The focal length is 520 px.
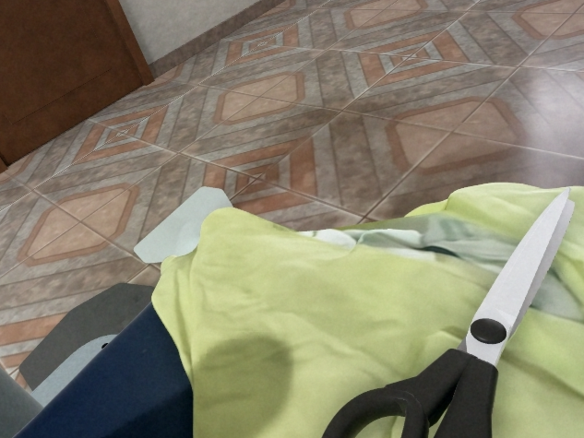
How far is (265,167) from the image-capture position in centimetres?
182.0

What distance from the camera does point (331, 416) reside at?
18.3 cm

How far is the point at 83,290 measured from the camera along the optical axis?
1550 mm

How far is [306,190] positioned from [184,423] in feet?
4.735

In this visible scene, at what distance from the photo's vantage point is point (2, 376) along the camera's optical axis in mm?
463

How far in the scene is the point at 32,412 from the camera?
481mm

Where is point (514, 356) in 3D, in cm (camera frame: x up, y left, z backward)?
(-5.0, -8.0, -18.9)

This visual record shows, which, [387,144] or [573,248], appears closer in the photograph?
[573,248]

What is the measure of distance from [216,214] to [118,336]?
3.27 inches

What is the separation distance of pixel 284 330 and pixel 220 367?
1.21 inches

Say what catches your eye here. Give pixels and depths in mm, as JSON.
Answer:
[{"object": "black handled scissors", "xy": [475, 388], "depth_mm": 165}]

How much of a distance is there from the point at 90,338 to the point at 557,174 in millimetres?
1305

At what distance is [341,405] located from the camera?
0.185 m

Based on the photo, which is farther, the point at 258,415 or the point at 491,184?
the point at 491,184

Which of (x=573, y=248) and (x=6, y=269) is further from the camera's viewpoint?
(x=6, y=269)

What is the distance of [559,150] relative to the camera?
1.474 metres

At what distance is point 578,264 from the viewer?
210 mm

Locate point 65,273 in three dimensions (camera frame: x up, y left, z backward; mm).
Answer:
(-172, 714, -1640)
